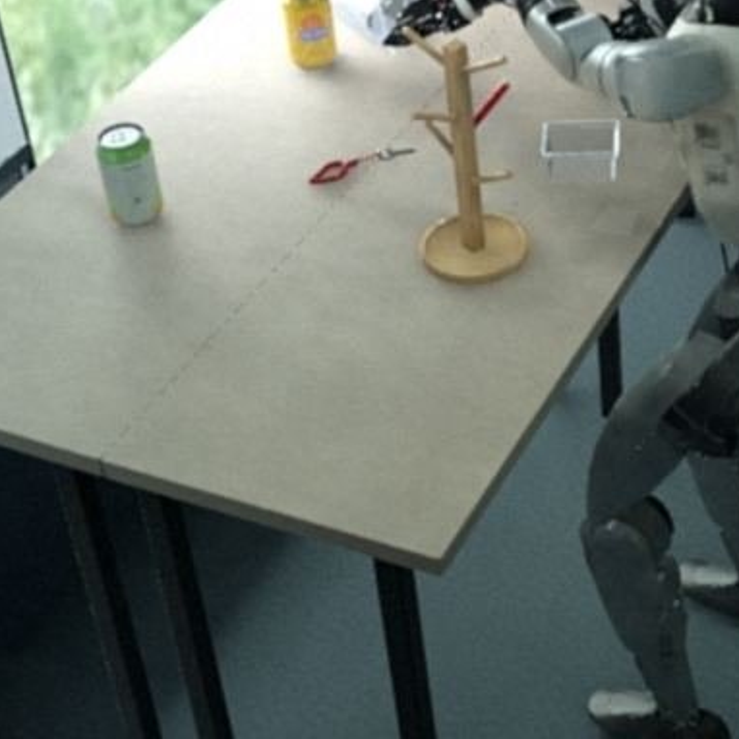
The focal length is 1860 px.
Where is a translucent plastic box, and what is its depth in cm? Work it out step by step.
Pixel: (563, 144)
Endpoints: (541, 151), (618, 151)
Apparent span = 618 - 541 = 77 px
Real span: about 9.5 cm
Distance from the camera = focal length * real span / apparent span = 1860 * 9.5 / 77 = 229.5 cm
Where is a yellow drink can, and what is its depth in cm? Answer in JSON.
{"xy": [306, 47], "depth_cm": 246.5}
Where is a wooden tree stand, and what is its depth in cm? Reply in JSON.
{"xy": [486, 256], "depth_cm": 209.5}
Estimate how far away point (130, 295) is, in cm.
210.1
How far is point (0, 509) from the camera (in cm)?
266.1
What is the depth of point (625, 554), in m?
2.292
